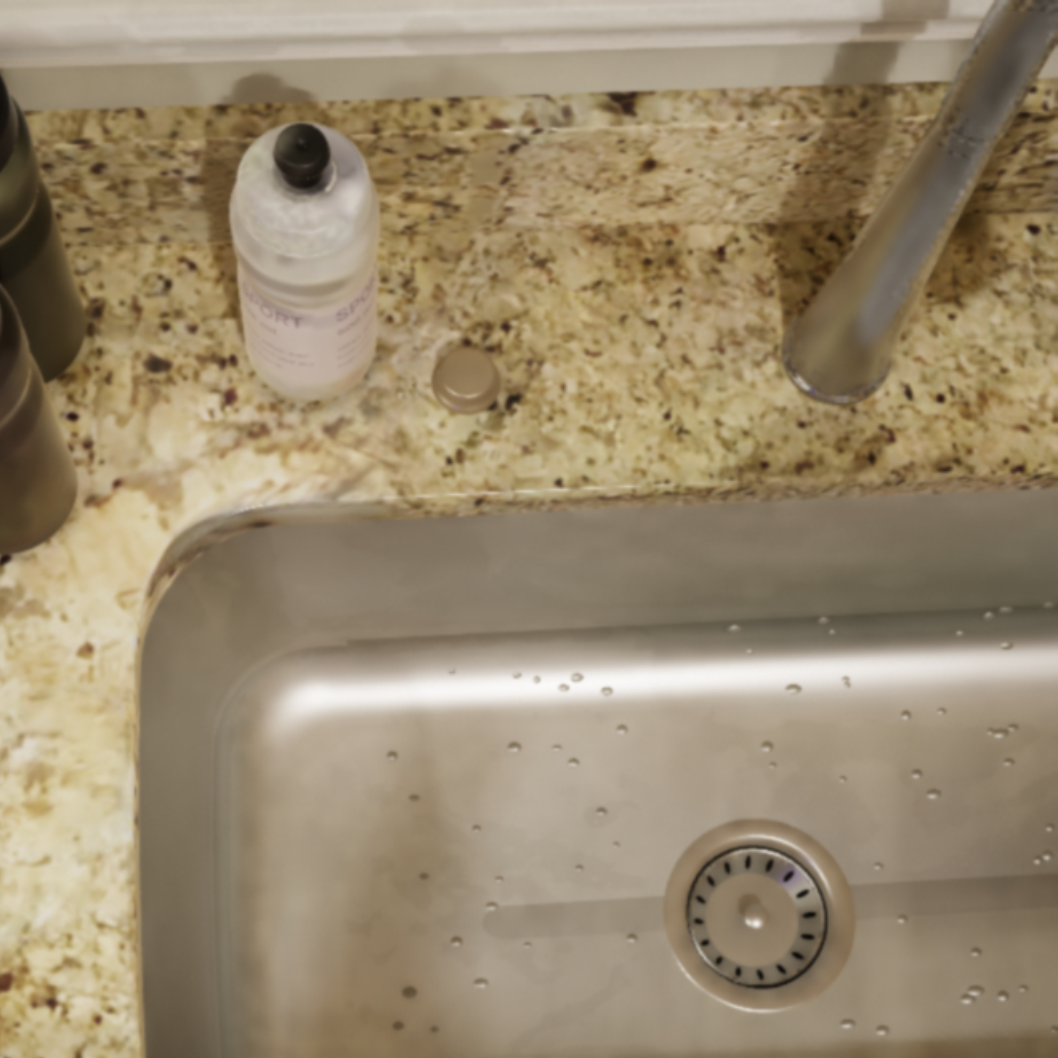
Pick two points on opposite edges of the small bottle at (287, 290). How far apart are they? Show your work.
True span: about 6.6 cm
Edges: (238, 291), (377, 289)
Apparent span = sqrt((377 - 238)^2 + (291 - 289)^2) = 139 px
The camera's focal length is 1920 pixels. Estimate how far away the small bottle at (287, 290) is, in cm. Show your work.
Distance = focal length * true span / apparent span = 1920 * 6.6 / 139 = 91.2 cm
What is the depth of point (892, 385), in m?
1.007
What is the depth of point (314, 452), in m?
0.981
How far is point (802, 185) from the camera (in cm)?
99.3
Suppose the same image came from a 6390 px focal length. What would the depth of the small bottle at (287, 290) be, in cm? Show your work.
Distance = focal length * true span / apparent span = 6390 * 6.6 / 139 = 303.4 cm
